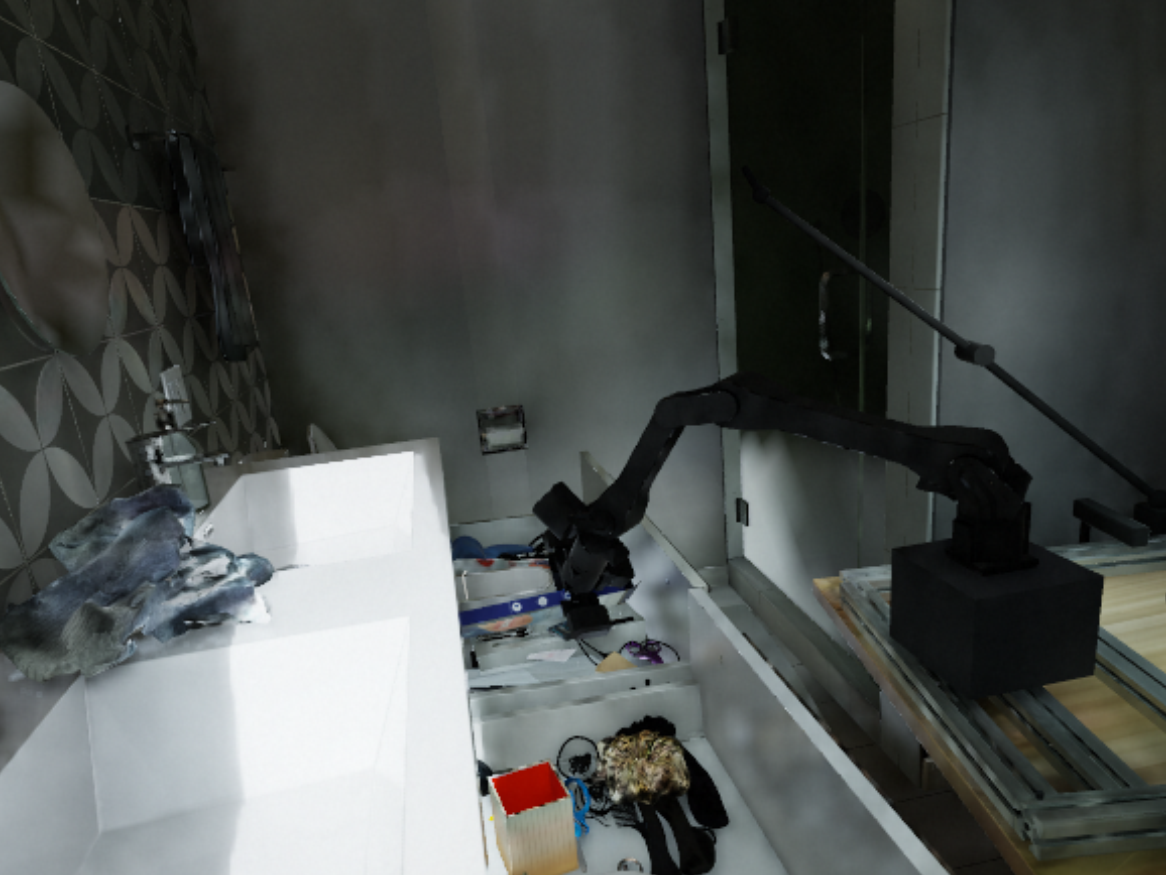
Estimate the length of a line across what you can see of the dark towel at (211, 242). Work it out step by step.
Real size ~ 48.2 cm
Edges: (187, 133), (238, 360)
Size in the image = sqrt((238 - 187)**2 + (360 - 133)**2) = 233 px
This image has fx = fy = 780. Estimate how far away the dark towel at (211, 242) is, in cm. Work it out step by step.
Distance from the camera = focal length * real size / size in the image = 780 * 48.2 / 233 = 161.4 cm
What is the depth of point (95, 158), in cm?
132.6
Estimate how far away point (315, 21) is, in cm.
217.3
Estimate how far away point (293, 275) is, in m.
2.339
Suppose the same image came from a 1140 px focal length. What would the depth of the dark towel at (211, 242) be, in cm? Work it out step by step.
Distance from the camera = focal length * real size / size in the image = 1140 * 48.2 / 233 = 235.8 cm
